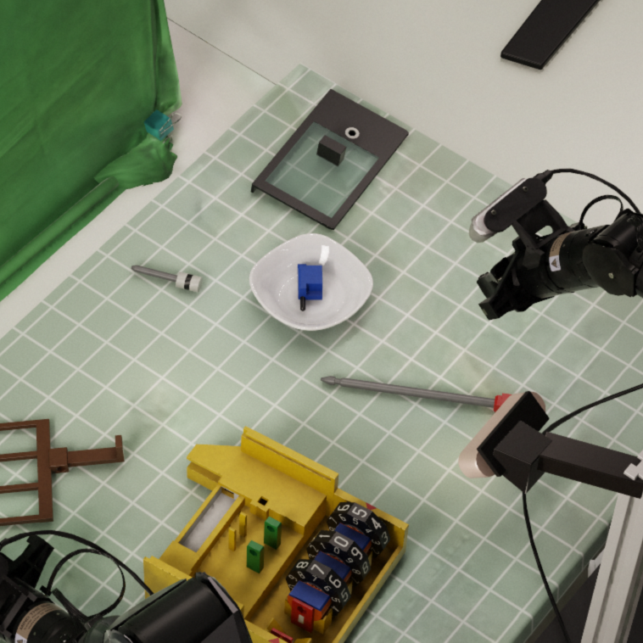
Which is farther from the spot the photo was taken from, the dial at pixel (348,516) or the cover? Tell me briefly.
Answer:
That would be the cover.
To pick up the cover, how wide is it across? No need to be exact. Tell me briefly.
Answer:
I'd say 0.1 m.
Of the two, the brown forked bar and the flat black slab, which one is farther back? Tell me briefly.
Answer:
The flat black slab, by depth.
